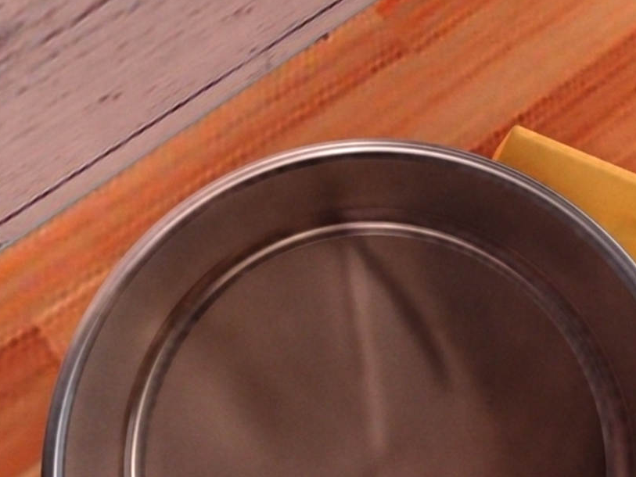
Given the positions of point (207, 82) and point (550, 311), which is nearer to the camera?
point (550, 311)

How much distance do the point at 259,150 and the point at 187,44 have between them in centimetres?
4.1

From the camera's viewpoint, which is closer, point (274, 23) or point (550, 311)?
point (550, 311)

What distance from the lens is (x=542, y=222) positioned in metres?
0.14

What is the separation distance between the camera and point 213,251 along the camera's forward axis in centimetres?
15.4

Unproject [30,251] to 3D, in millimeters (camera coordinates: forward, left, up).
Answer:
(220, 73, -3)

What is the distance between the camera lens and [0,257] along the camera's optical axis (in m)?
0.22

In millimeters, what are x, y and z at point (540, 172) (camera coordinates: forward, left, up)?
(171, -45, 13)

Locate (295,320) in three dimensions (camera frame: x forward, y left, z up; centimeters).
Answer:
(16.0, 0.4, -1.5)

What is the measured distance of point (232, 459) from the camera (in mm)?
154

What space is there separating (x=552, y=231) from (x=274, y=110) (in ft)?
0.35

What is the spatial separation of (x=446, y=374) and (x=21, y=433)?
111 mm

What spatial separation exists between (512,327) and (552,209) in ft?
0.10

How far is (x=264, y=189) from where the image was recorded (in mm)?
143

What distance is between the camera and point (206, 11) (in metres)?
0.19

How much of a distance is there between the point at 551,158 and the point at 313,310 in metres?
0.06

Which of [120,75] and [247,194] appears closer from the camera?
[247,194]

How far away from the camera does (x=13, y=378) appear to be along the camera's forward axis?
0.696ft

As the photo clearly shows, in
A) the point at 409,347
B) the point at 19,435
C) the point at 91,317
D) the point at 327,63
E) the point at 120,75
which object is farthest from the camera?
the point at 327,63

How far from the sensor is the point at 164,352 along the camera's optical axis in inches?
6.27

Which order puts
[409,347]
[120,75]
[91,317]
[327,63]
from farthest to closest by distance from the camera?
[327,63] → [120,75] → [409,347] → [91,317]

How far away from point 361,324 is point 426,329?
1.2 cm

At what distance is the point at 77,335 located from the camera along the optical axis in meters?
0.13
